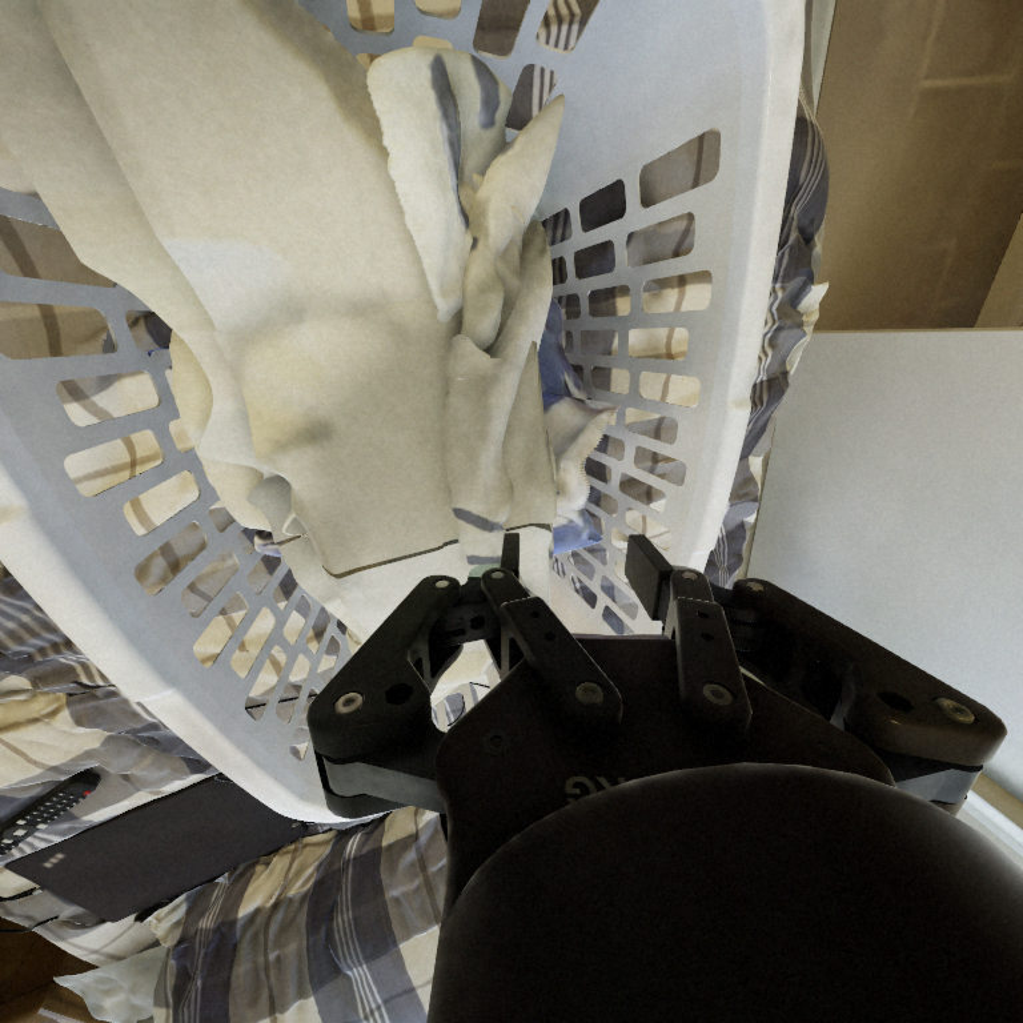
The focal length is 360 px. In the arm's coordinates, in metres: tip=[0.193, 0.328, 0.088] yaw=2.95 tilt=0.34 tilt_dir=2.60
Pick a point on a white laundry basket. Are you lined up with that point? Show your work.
White laundry basket: pixel (739, 64)
Where the gripper would land: (537, 511)
Offset right in the picture ~ 0.110 m
Offset up in the picture ~ 0.213 m
Picture right, in the arm's axes = (cos(yaw), sin(yaw)) = (cos(2.95), sin(2.95)) = (-0.982, 0.190)
Picture up, in the arm's axes = (-sin(yaw), cos(yaw)) = (-0.190, -0.982)
Move = offset right * picture right + offset up * picture up = 0.110 * (-0.982, 0.190) + 0.213 * (-0.190, -0.982) = (-0.148, -0.188) m
Goal = tip + move = (0.193, 0.328) + (-0.148, -0.188) = (0.045, 0.140) m
Distance to move = sqrt((-0.148)**2 + (-0.188)**2) = 0.239 m
Lined up (within 0.02 m)? 0.239 >= 0.02, so no
